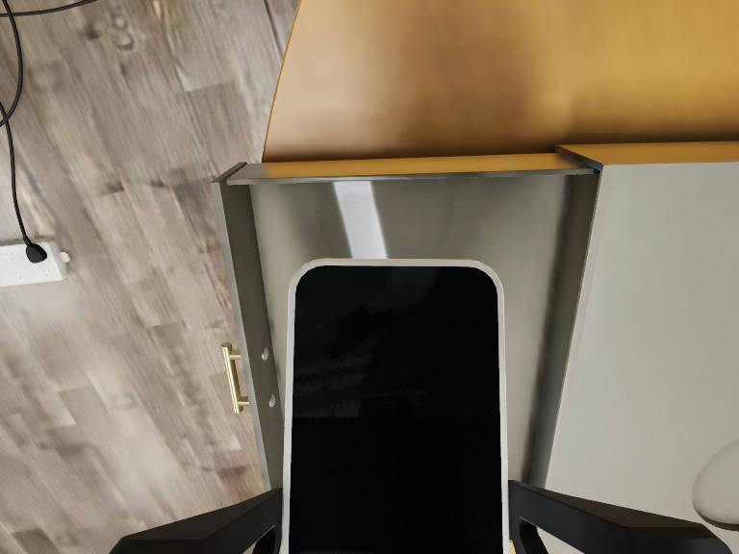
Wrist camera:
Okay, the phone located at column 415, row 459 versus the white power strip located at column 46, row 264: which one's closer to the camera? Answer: The phone.
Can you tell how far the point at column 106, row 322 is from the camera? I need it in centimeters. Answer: 112.2 centimeters.
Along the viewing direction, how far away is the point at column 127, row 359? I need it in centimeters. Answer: 116.5 centimeters.
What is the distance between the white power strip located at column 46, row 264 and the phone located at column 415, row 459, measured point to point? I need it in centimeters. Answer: 113.6 centimeters.
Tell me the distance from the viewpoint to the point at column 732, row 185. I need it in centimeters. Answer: 18.7 centimeters.
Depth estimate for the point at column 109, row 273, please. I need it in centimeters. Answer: 106.9 centimeters.
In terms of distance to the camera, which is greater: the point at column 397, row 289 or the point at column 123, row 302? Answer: The point at column 123, row 302.
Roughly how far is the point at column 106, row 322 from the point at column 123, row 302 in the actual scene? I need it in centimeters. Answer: 7.7 centimeters.
